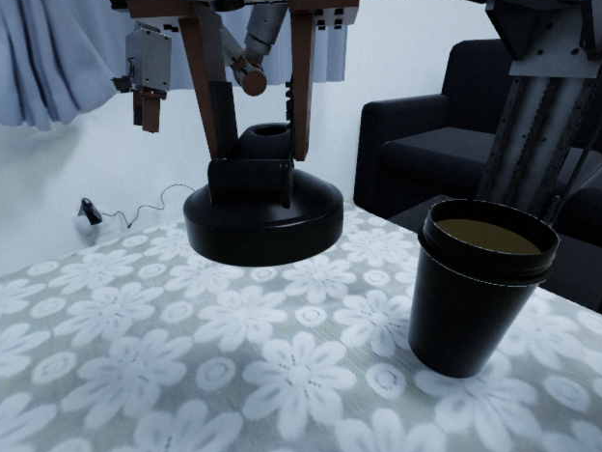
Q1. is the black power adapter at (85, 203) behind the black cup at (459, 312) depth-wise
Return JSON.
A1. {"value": true}

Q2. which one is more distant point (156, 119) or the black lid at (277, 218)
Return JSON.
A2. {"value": "point (156, 119)"}

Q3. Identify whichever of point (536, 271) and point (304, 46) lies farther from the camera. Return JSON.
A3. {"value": "point (536, 271)"}

